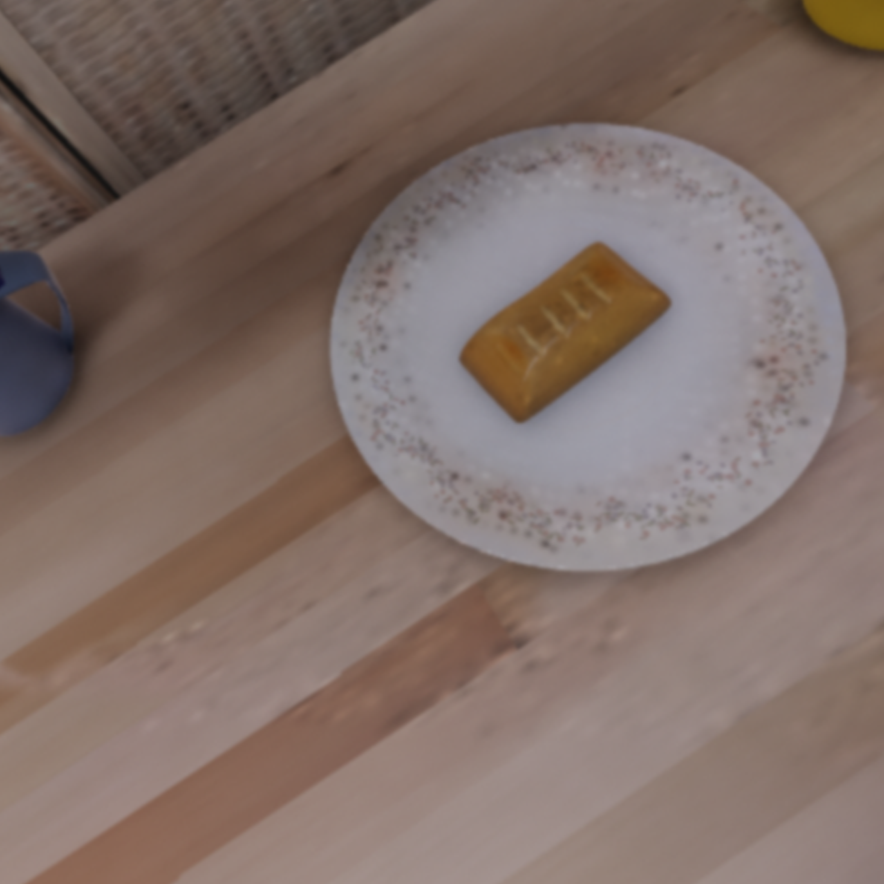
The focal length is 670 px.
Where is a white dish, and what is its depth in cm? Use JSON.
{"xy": [480, 215], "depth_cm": 39.8}
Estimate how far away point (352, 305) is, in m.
0.382
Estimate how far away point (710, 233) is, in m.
0.357
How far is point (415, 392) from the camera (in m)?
0.361
